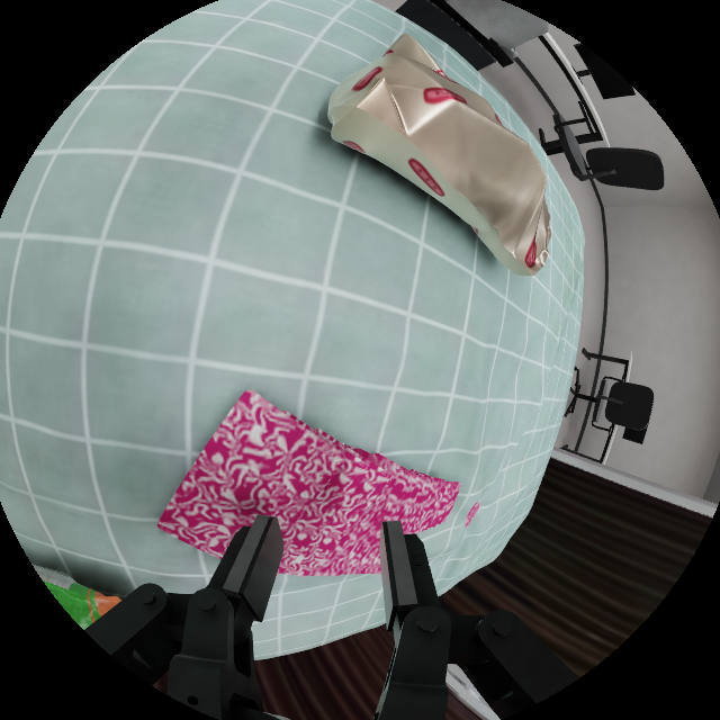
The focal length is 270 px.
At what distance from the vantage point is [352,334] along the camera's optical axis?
11.8 cm

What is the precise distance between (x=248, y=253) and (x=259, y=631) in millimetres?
258

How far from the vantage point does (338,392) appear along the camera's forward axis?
0.400 feet

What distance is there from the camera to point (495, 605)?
0.301 meters

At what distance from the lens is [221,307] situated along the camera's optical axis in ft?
0.290

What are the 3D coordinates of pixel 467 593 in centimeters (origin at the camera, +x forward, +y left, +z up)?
(35.2, -21.2, -46.1)

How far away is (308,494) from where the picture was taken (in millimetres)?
112

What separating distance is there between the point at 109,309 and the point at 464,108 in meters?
0.156

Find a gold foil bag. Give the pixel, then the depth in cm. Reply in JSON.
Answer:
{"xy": [459, 158], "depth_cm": 8.4}

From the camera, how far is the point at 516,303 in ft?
0.624

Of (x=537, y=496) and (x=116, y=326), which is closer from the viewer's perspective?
(x=116, y=326)

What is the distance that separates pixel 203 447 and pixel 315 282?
0.274 ft

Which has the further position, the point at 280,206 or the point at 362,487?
the point at 362,487

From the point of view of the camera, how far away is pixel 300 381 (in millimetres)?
112

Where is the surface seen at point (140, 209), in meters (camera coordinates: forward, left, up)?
(0.064, 0.082, 0.056)

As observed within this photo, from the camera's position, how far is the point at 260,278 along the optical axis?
9.4cm

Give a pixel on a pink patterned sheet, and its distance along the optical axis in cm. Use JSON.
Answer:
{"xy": [342, 492], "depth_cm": 12.2}

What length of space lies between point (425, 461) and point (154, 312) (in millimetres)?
170

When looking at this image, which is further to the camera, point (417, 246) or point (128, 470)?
point (417, 246)
